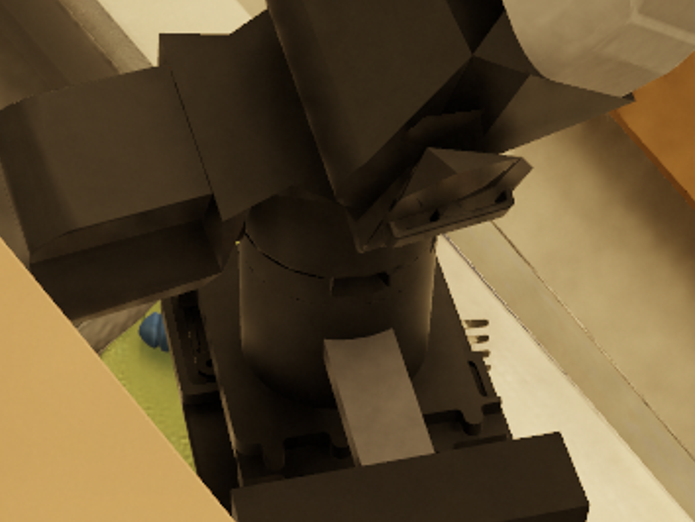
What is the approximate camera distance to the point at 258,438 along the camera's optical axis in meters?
0.499

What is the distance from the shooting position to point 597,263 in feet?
4.712

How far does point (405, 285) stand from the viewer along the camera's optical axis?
0.480 meters

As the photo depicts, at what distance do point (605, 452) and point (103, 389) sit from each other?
48.3 centimetres

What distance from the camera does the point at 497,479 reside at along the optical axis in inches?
17.80

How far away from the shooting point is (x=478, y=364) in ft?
1.782

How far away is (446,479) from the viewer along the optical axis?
45.2 centimetres

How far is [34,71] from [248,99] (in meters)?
0.354

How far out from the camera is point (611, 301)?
1429mm

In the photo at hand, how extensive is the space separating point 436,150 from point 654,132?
3.392ft

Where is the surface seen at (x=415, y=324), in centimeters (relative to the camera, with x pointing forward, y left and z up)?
(49.8, -2.0, -1.8)

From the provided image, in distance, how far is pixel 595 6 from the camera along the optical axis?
346 mm

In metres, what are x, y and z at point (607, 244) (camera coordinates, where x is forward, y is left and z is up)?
(1.443, -0.218, 0.014)

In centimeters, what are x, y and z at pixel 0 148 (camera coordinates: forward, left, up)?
(41.4, 8.2, 2.7)

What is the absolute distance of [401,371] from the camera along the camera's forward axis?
478mm

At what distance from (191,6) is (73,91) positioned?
0.976 feet
